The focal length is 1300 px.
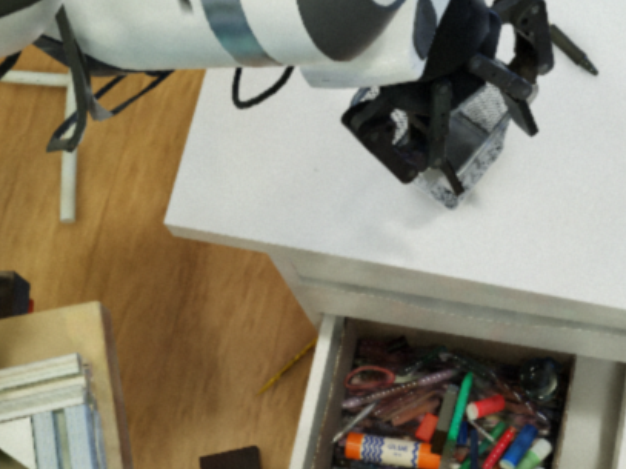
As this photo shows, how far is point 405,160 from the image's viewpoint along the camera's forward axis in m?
0.793

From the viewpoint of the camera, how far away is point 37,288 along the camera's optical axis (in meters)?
1.828

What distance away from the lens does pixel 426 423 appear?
1.283 meters

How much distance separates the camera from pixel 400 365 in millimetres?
1335

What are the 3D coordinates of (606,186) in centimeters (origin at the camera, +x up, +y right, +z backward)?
(3.8, 22.8, -99.4)

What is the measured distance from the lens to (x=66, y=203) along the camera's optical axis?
183.8cm

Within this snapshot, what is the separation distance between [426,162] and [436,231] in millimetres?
200

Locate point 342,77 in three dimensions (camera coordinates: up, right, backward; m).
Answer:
(0.080, 0.015, -0.668)

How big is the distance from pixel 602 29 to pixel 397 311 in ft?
1.059

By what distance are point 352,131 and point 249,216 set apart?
0.885 ft

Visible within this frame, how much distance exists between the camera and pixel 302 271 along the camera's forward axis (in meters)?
1.151

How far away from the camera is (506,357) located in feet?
4.341

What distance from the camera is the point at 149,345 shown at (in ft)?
5.841

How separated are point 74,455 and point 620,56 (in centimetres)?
51.6

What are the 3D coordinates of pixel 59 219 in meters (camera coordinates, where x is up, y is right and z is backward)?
(0.020, -0.345, -1.855)

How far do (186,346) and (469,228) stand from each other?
2.752ft

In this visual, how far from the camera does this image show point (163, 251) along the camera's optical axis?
1819 mm
